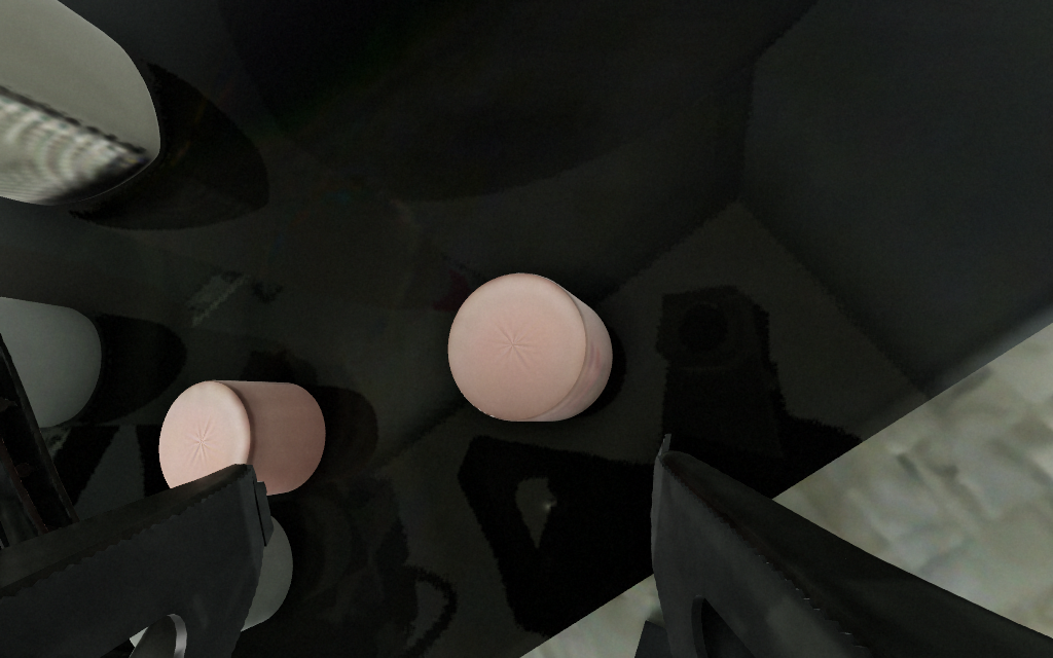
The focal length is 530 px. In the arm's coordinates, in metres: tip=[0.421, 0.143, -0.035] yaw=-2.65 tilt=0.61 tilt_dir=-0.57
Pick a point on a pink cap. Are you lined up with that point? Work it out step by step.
Pink cap: pixel (565, 355)
Going straight down, the gripper lands at: (522, 473)
Gap right in the image ≈ 0.014 m
Gap up in the image ≈ 0.020 m
Image right, in the arm's axes = (cos(yaw), sin(yaw)) = (cos(-2.65), sin(-2.65)) = (-0.882, -0.472)
Image up, in the arm's axes = (-sin(yaw), cos(yaw)) = (0.472, -0.882)
Move = gap right × image right + gap up × image up = 0.014 × (-0.882, -0.472) + 0.020 × (0.472, -0.882) = (-0.003, -0.024) m
Goal = tip + move = (0.421, 0.143) + (-0.003, -0.024) = (0.418, 0.119) m
Length of the move = √((-0.003)² + (-0.024)²) = 0.024 m
Lined up (within 0.02 m)? 0.024 ≥ 0.02, so no
